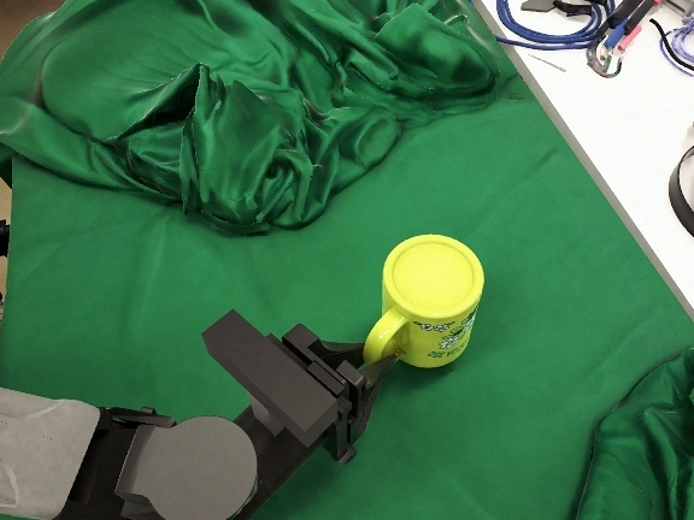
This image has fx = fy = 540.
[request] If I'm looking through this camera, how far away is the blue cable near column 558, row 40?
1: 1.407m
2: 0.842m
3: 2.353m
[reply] 2
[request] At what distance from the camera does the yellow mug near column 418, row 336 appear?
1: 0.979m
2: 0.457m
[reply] 2
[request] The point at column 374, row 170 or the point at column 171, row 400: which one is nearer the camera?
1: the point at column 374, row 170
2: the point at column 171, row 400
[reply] 2
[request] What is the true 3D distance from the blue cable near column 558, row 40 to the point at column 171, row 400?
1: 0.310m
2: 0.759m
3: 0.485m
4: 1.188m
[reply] 2
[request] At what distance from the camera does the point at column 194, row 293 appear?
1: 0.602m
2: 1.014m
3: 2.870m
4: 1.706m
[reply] 1
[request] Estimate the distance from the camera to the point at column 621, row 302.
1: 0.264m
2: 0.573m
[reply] 2
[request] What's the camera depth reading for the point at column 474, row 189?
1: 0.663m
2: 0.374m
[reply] 1
